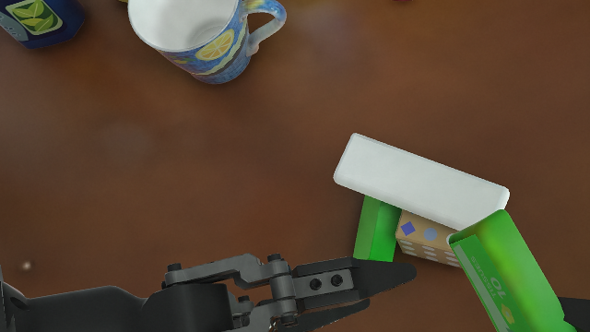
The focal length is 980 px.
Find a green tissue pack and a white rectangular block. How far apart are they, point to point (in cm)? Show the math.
Green tissue pack: at (508, 292), depth: about 49.0 cm
White rectangular block: at (404, 168), depth: about 75.4 cm
Gap in the image plane: about 6.5 cm
Depth gap = 75.4 - 49.0 = 26.4 cm
Straight-line distance = sqrt(gap in the image plane^2 + depth gap^2) = sqrt(6.5^2 + 26.4^2) = 27.2 cm
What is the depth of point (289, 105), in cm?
86.5
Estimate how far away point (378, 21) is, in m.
0.872
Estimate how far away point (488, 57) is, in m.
0.840
